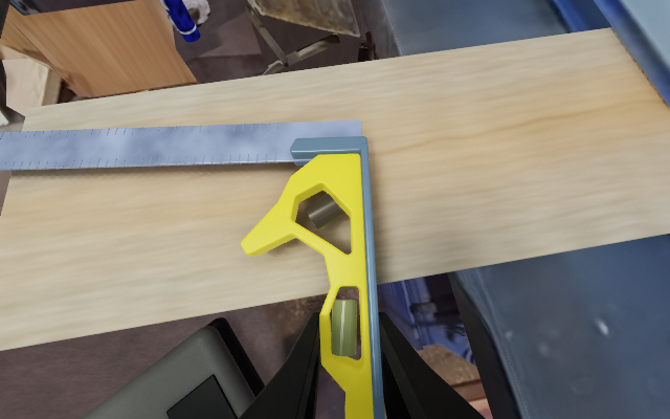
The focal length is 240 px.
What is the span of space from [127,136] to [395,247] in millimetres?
167

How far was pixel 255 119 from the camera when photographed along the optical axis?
0.161m

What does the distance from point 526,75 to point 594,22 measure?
5.65 inches

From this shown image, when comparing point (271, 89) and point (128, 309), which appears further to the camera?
point (271, 89)

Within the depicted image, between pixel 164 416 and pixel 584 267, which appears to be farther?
pixel 164 416

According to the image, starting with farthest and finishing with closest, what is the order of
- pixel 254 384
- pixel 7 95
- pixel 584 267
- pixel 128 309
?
pixel 7 95 > pixel 254 384 > pixel 584 267 > pixel 128 309

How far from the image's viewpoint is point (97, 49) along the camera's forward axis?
106.7cm

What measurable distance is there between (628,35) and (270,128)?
0.872 ft

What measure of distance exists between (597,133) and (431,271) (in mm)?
148

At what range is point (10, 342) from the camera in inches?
4.85

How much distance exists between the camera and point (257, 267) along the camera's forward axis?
133mm

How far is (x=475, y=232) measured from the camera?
0.138 m

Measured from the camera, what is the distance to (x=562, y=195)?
14.4 centimetres

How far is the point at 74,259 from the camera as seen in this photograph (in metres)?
0.135

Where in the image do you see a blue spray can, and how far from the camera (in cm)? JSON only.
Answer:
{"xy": [190, 31], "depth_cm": 87.0}

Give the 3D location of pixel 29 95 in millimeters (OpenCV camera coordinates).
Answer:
(-1338, -498, 1039)

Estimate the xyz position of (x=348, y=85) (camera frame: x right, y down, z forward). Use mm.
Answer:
(9, -89, 169)

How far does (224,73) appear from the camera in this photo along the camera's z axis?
1.076 metres
